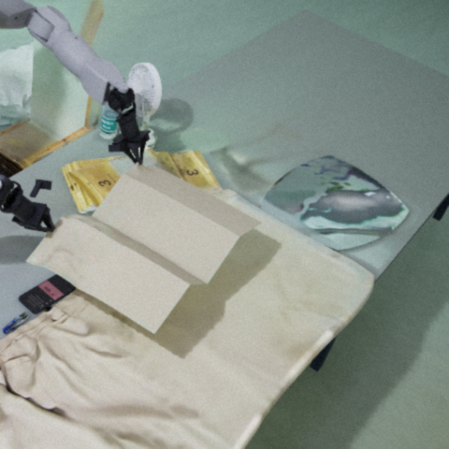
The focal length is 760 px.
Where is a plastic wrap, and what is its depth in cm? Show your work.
Position in the image: (350, 202)
Endpoints: (285, 174), (387, 233)
Size in pixels = √((387 − 285)² + (233 − 174)²) = 118 px
Actual size ≈ 42.8 cm
Distance = focal length × actual size ÷ size in pixels = 760 × 42.8 ÷ 118 = 275.7 cm
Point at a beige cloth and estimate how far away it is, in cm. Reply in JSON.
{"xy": [158, 262], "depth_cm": 206.2}
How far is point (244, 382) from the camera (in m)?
2.099
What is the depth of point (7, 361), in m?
2.023
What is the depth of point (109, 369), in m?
2.045
